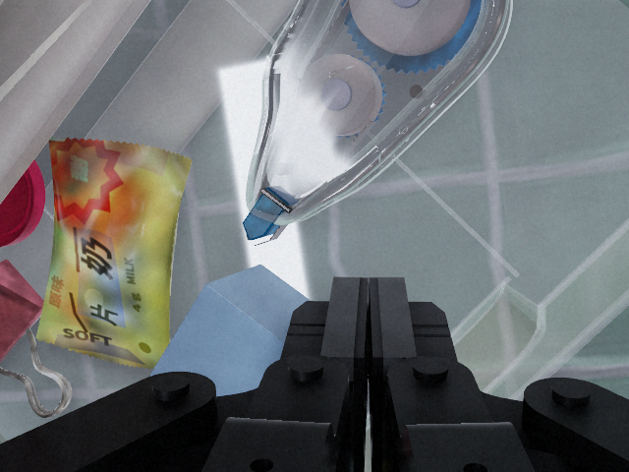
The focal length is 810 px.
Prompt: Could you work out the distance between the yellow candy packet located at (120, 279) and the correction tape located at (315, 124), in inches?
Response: 2.5 inches

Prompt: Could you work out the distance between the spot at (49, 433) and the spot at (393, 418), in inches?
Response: 1.7 inches

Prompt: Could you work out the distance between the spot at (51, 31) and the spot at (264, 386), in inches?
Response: 3.1 inches

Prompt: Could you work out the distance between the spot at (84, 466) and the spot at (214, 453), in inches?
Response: 0.7 inches

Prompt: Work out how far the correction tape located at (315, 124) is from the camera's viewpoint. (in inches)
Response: 7.2 inches

